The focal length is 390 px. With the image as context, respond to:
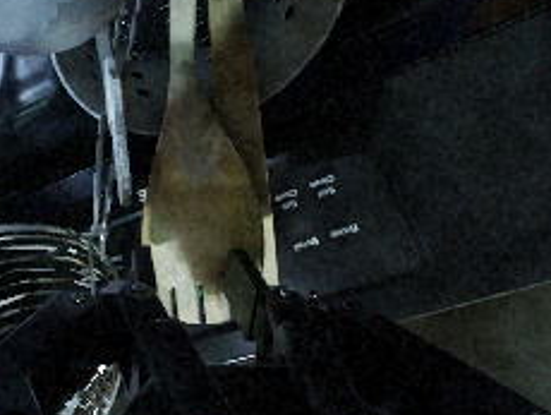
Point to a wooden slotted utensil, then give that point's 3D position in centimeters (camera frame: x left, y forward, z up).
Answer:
(190, 224), at (4.3, 18.3, -0.8)

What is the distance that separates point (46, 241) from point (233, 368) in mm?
234

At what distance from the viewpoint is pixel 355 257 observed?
0.856 feet

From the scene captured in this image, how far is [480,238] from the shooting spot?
26.0 centimetres

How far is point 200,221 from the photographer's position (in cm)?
18.2

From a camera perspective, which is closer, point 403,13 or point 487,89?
point 487,89

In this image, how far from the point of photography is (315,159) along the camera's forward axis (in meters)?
0.27

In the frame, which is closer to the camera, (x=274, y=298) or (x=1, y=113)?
(x=274, y=298)

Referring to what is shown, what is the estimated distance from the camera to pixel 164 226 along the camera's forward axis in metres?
0.18

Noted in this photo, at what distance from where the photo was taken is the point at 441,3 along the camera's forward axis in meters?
0.33

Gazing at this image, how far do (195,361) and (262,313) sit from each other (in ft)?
0.17

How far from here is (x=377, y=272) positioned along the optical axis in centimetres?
26.0

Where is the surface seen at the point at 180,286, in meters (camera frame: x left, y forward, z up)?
(0.047, 0.181, -0.038)

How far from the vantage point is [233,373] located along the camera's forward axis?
0.10 metres

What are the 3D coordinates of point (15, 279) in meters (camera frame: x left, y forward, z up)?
(0.203, 0.258, -0.057)

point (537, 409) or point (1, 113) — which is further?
point (1, 113)

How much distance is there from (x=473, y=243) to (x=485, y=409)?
6.52 inches

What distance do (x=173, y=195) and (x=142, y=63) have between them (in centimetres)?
9.2
